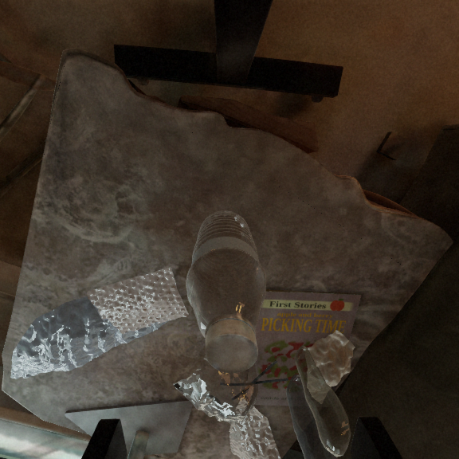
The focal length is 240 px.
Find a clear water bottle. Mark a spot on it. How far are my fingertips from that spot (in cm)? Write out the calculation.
Where the fingertips would meet: pixel (236, 399), depth ~ 10.1 cm
Clear water bottle: pixel (223, 270), depth ~ 16.2 cm
Ahead = object depth - fingertip depth = 16.2 - 10.1 = 6.1 cm
Right of the fingertips ~ -0.5 cm
Down from the fingertips ~ -4.5 cm
Distance = sqrt(ahead**2 + right**2 + down**2) = sqrt(6.1**2 + (-0.5)**2 + (-4.5)**2) = 7.6 cm
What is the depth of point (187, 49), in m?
0.735
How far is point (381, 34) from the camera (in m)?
0.723
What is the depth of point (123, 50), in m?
0.629
